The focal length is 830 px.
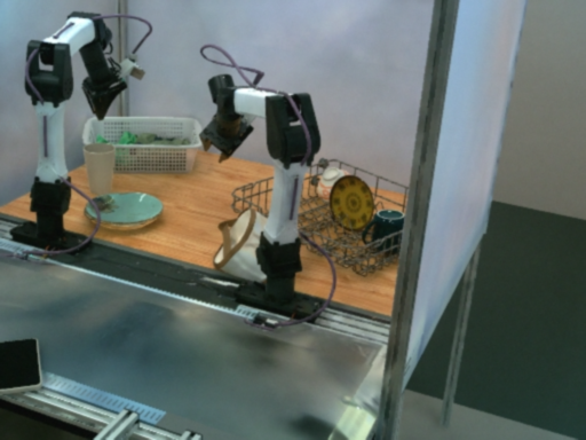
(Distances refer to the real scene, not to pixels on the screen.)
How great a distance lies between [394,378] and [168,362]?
17.83 inches

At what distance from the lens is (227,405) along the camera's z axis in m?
1.499

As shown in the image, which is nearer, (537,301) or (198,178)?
(198,178)

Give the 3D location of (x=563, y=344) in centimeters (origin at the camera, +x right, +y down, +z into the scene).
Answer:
(104.8, 48.1, 321.8)

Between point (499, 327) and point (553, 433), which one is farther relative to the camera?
point (499, 327)

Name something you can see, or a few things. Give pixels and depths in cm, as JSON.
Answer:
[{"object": "white basket", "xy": [94, 127], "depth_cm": 261.1}, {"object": "yellow brown patterned dish", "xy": [353, 193], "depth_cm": 221.1}, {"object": "teal plate", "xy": [126, 211], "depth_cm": 219.8}, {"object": "grey dish rack", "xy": [315, 179], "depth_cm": 243.9}, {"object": "beige cup", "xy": [103, 172], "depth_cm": 229.5}]

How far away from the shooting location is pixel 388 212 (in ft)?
6.923

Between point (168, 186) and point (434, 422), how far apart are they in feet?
3.814

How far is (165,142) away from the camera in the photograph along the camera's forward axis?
2.585 m

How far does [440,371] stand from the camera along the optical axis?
299.1cm

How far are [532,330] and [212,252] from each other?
173.0 centimetres

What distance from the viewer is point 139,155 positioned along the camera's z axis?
2.449 meters

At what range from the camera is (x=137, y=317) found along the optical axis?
68.77 inches

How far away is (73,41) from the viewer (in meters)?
1.953

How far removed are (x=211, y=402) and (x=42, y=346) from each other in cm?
37.3

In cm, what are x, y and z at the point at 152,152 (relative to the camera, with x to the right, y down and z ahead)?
(-41.7, -19.9, 247.2)

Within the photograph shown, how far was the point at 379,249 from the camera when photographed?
82.18 inches

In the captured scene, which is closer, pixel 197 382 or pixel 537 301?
pixel 197 382
